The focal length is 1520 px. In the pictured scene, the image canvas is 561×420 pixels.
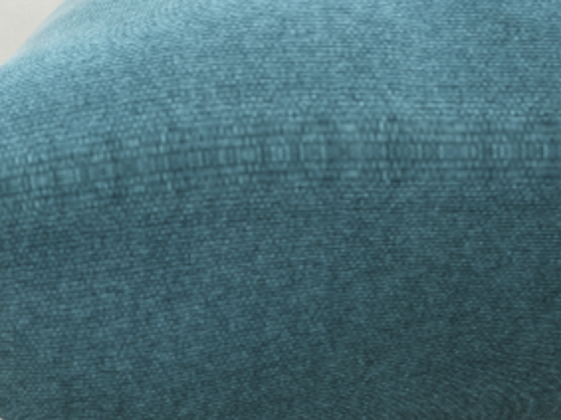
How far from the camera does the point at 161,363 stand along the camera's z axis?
15.25 inches

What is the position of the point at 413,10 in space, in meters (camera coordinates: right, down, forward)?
(0.034, -0.050, 0.387)

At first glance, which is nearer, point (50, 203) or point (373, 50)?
point (50, 203)

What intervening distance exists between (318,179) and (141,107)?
0.046 metres

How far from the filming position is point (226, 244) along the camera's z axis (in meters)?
0.376

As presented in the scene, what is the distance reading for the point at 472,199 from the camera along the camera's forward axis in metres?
0.383

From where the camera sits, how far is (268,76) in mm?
372

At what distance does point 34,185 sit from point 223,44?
6.0 centimetres

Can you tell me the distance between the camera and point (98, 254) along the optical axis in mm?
366

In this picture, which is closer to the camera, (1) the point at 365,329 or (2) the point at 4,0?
(1) the point at 365,329

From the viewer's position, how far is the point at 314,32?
378 mm

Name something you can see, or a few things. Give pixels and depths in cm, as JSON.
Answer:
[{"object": "blue cushion", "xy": [395, 56], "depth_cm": 37.9}]

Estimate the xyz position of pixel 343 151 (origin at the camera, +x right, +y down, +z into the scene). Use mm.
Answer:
(15, -14, 370)

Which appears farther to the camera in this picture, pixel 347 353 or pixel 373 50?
pixel 347 353

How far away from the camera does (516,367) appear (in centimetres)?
42.4

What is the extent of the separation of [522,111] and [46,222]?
12.0cm

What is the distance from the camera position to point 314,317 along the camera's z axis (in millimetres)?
395

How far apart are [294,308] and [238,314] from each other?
15mm
